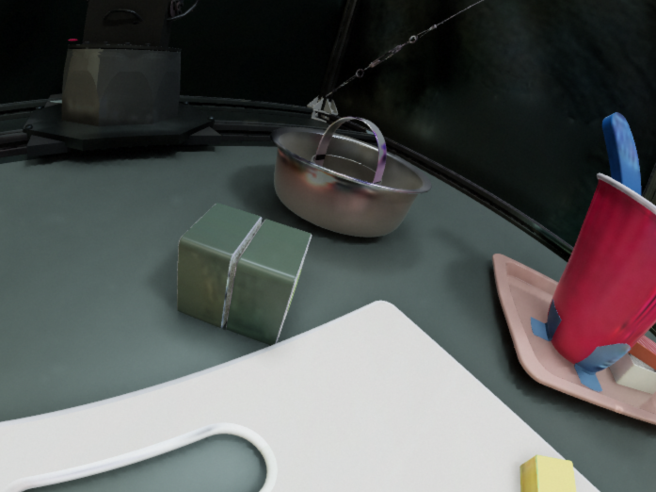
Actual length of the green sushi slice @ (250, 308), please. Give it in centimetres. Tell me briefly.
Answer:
Around 4.8 cm, longest side.
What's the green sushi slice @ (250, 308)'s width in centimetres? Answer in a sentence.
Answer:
My estimate is 2.1 cm.
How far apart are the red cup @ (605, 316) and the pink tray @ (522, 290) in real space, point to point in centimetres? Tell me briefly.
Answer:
About 9.4 cm, straight-line.
